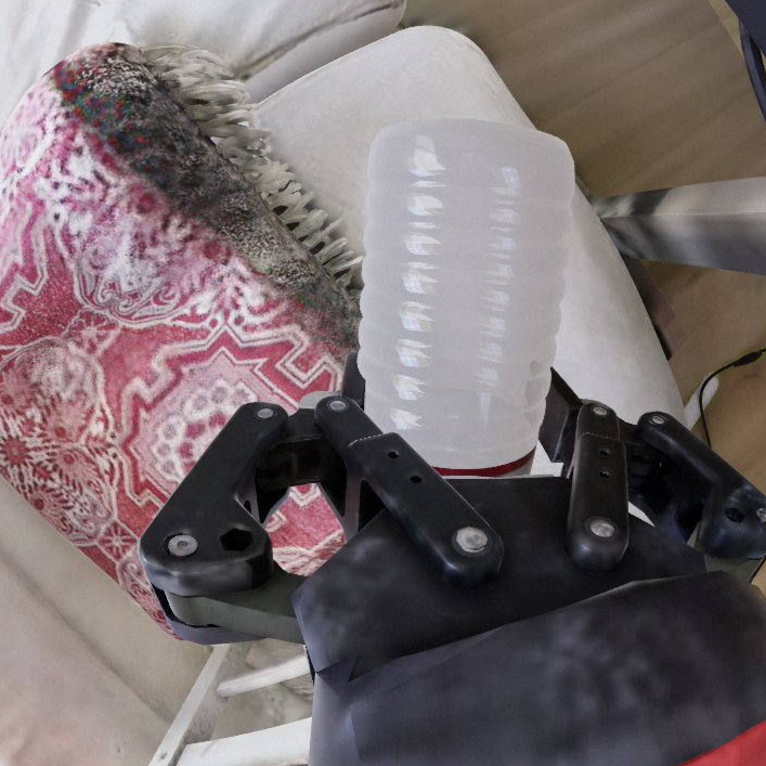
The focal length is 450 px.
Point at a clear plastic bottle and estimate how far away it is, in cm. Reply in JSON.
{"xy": [475, 325], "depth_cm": 11.4}
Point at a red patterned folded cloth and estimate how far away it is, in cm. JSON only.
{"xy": [63, 304], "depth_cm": 25.4}
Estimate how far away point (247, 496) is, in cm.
9.1
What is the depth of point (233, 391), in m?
0.293
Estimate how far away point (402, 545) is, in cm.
7.4
